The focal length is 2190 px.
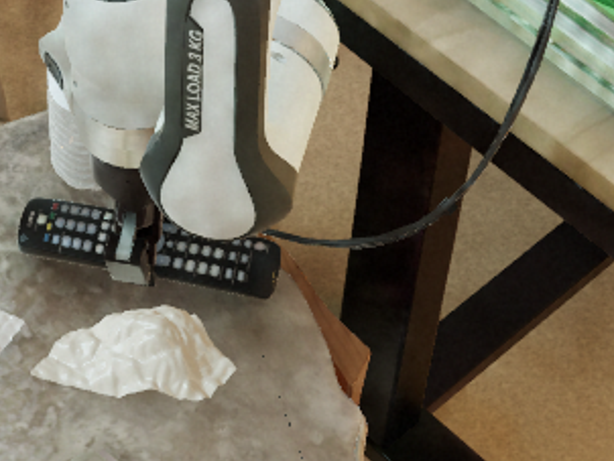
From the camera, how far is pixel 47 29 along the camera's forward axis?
8.597 feet

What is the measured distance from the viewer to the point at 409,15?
168.4 centimetres

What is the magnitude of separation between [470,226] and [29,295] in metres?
0.880

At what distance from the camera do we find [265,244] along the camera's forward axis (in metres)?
1.687

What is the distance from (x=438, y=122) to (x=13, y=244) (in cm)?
35.0

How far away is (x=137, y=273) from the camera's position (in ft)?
5.231

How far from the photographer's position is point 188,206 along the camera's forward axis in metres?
1.375

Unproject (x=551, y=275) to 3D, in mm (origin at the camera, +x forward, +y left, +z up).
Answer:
(2307, -255, -47)

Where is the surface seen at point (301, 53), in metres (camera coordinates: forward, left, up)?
(1.408, 0.003, 0.113)

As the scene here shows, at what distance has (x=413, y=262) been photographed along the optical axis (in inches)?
74.84

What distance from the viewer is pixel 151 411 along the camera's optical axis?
5.394 ft

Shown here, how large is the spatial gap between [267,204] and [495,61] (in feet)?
1.153

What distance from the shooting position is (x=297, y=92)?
4.589ft

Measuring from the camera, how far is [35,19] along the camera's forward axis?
2629 millimetres

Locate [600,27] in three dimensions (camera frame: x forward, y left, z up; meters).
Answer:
(1.631, -0.216, 0.150)
